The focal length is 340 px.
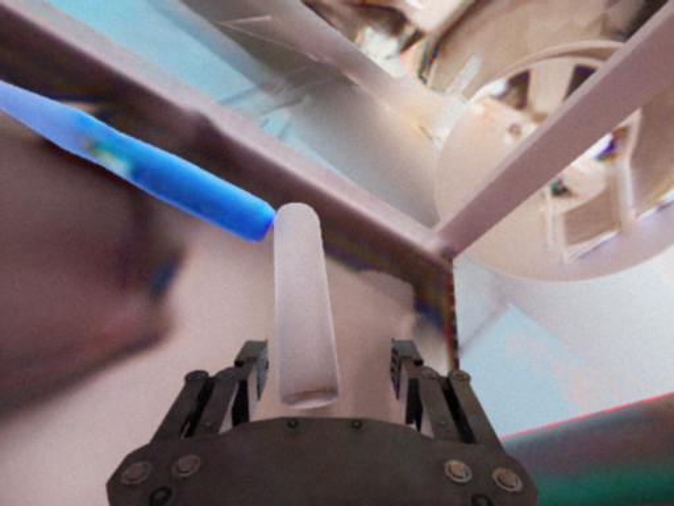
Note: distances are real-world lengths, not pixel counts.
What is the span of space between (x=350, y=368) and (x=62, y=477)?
14.8 cm

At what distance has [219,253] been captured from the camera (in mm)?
228

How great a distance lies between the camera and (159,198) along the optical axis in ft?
0.73

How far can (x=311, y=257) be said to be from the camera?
0.22m

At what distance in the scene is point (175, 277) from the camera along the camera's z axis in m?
0.20

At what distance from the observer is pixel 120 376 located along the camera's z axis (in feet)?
0.53

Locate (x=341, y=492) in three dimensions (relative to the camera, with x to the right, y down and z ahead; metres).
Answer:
(0.001, 0.049, 0.070)

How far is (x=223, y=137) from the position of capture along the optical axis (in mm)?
268

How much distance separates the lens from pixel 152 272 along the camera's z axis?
0.20 m

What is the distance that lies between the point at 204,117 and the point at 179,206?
81mm

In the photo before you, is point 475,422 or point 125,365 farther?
point 125,365

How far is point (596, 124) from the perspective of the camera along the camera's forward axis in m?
0.20

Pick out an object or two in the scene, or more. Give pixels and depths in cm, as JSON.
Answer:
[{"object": "grey-brown cylinder", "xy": [299, 311], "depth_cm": 19.3}, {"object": "blue screwdriver", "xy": [46, 113], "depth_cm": 20.2}]

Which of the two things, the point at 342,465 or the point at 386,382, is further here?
the point at 386,382

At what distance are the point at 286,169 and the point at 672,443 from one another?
1.006 feet

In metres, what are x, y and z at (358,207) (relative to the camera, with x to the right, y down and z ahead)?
(0.018, -0.038, 0.287)

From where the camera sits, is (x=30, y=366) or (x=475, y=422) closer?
(x=475, y=422)

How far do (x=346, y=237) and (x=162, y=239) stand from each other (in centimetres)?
14.6
